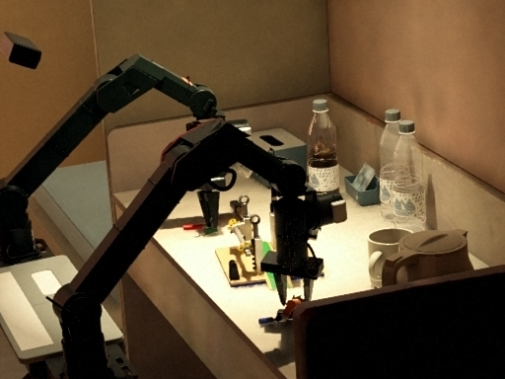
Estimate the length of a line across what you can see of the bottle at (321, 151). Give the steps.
Actual span ≈ 5.8 cm
Endpoints: (308, 152), (336, 151)
Span in pixels = sqrt((336 - 308)^2 + (152 - 151)^2) = 28 px
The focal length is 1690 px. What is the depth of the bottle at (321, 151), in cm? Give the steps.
Distance from the camera = focal length * actual span / span in pixels = 1690 * 5.8 / 28 = 350.1 cm
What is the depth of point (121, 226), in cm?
282.7
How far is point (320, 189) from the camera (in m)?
3.585
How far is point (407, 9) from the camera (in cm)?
342.3
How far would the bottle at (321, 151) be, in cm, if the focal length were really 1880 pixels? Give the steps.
Distance from the camera = focal length * actual span / span in pixels = 1880 * 5.8 / 28 = 389.4 cm
